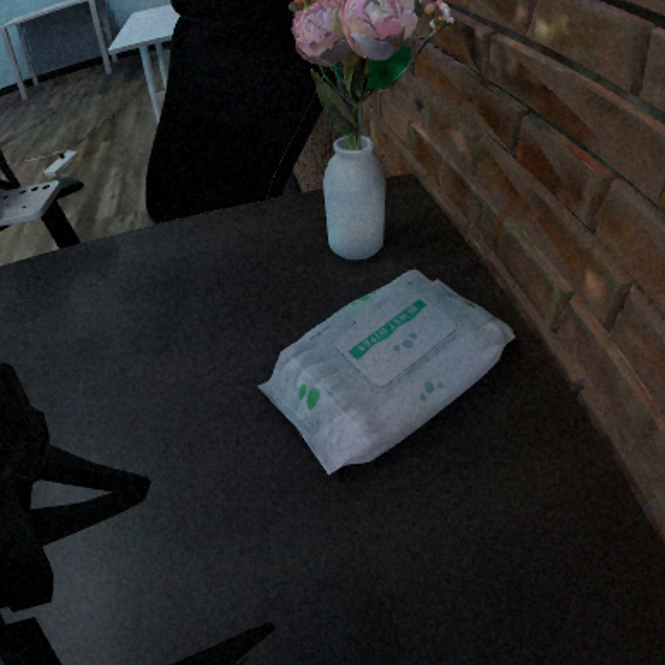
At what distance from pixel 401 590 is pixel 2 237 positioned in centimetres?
239.7

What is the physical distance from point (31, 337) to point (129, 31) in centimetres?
164.9

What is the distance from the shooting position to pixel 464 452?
0.371m

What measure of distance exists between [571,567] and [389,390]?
0.646 feet

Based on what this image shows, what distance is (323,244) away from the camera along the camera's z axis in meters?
0.550

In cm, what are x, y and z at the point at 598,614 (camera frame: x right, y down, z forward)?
(18.9, 20.4, 27.2)

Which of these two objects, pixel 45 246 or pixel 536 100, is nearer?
pixel 536 100

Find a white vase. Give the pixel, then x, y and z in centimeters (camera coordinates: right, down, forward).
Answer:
(346, 225), at (1.4, -10.9, 49.0)

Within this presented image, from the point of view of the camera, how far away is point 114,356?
0.452 metres

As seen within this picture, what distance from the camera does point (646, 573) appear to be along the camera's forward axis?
285 millimetres

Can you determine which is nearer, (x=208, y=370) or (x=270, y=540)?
(x=270, y=540)

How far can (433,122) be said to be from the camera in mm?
569

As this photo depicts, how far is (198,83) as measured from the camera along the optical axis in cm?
100.6

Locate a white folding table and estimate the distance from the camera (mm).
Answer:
[141, 23], 1631 mm

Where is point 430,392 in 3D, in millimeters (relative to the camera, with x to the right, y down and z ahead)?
(76, 47, 372)

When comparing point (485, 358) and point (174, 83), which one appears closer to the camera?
point (485, 358)

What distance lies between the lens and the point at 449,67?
19.09 inches

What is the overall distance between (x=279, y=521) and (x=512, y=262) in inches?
13.29

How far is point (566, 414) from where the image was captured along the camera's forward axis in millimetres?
385
